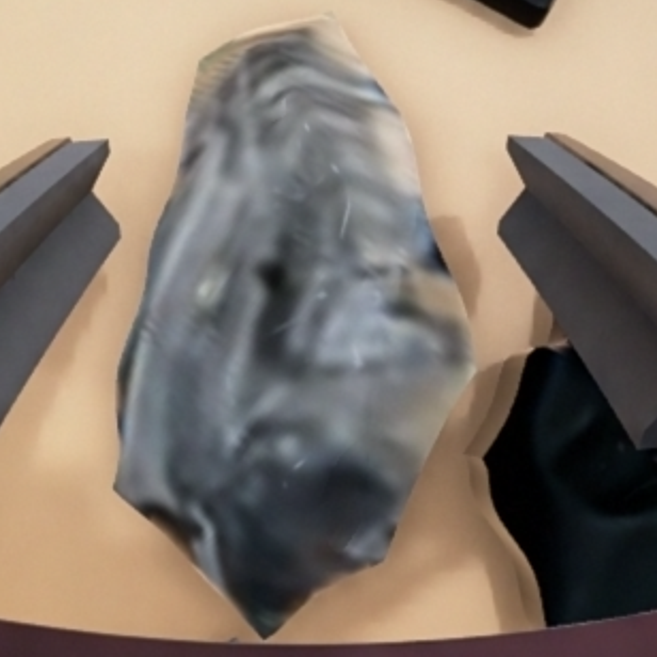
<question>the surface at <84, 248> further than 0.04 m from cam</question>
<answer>yes</answer>
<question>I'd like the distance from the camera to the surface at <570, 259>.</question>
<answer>0.087 m</answer>
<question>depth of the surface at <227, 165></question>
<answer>0.124 m</answer>
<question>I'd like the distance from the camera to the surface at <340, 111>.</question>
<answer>0.123 m</answer>
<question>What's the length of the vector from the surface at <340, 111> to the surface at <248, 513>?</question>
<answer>0.081 m</answer>
